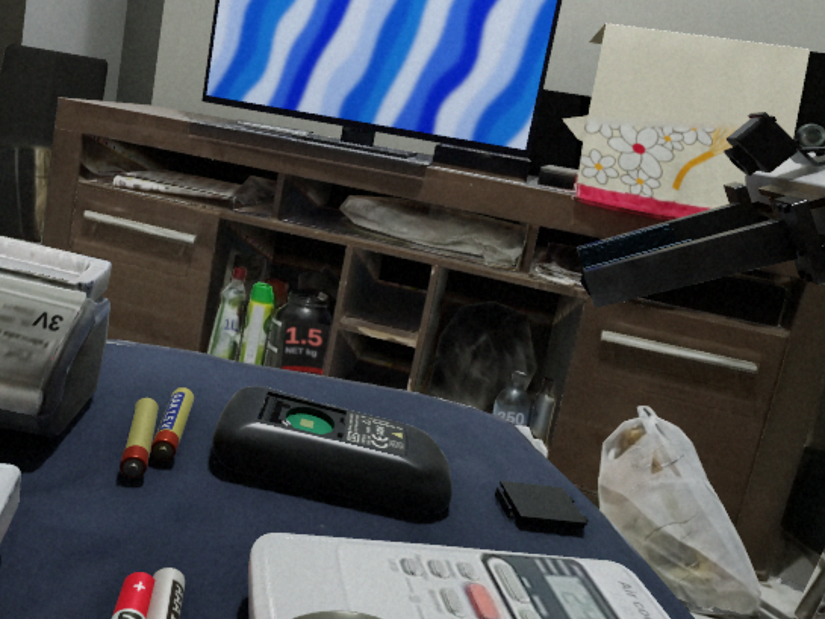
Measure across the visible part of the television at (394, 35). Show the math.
Actual span: about 72.2 cm
Edge pixels: (213, 11), (549, 57)
Apparent span = sqrt((549 - 213)^2 + (57 - 11)^2) = 339 px
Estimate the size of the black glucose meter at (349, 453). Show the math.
Actual span: about 9.4 cm
Edge pixels: (218, 421), (450, 479)
Apparent span = sqrt((450 - 218)^2 + (479 - 421)^2) = 239 px
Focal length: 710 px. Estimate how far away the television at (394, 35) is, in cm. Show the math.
Depth = focal length * actual span / apparent span = 710 * 72.2 / 339 = 151.2 cm
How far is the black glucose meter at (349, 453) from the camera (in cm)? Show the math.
Depth = focal length * actual span / apparent span = 710 * 9.4 / 239 = 27.9 cm
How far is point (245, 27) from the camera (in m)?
1.555
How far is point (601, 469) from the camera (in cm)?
127.2
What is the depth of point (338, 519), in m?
0.260
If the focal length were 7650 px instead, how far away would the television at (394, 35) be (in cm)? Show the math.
Depth = focal length * actual span / apparent span = 7650 * 72.2 / 339 = 1629.3 cm
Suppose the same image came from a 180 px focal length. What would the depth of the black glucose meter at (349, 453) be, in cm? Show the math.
Depth = focal length * actual span / apparent span = 180 * 9.4 / 239 = 7.1 cm
